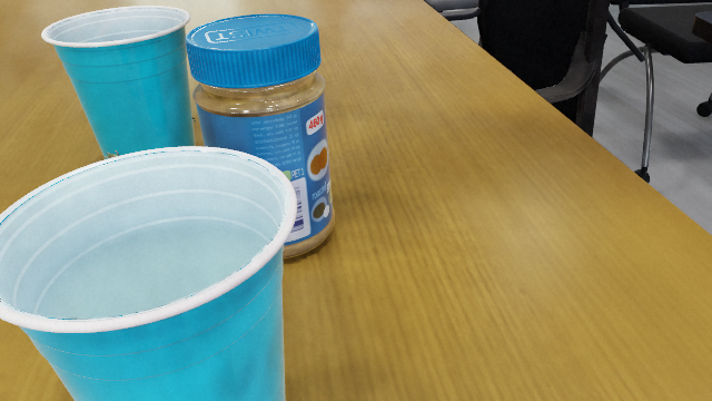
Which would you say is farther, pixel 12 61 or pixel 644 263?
pixel 12 61

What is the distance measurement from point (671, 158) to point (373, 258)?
1.94 m

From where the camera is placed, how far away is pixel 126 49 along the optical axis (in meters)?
0.35

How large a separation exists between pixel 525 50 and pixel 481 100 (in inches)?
27.97

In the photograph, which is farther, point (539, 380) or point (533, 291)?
point (533, 291)

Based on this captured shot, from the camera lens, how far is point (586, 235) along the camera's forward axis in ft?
1.18

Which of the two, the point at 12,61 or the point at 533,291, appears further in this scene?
the point at 12,61

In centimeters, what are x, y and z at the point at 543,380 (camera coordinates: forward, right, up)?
(26.4, 8.7, -8.3)

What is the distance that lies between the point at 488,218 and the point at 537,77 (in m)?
0.88

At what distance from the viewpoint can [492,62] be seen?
64.1 centimetres

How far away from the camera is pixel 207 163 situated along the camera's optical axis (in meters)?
0.22

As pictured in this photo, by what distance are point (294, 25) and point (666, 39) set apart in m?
1.66

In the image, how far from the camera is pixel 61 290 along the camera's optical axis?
0.20 metres

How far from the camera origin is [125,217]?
0.717 ft

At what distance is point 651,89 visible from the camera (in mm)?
1740

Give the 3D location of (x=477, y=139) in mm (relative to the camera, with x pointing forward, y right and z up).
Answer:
(478, 102, 51)

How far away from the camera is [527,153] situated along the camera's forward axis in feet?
1.49
